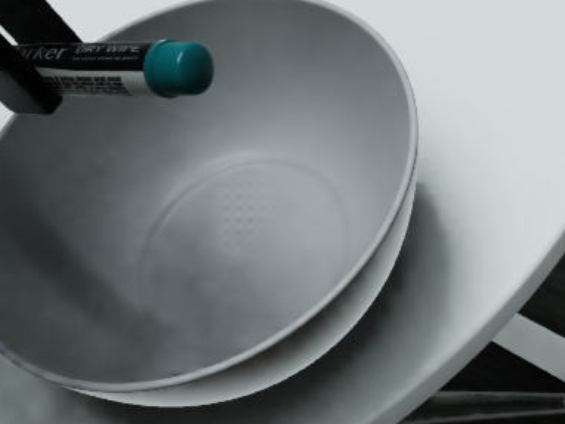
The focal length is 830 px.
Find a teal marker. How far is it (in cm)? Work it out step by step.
Location: (117, 76)
Edges: (113, 41), (113, 97)
Size in pixels = 97 - 41 = 56 px
Real size ~ 1.6 cm
Distance = focal length * real size / size in pixels = 830 * 1.6 / 56 = 23.7 cm
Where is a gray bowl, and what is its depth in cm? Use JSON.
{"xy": [92, 278], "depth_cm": 33.7}
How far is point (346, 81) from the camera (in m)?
0.337
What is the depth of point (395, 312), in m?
0.309
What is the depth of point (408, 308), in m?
0.309
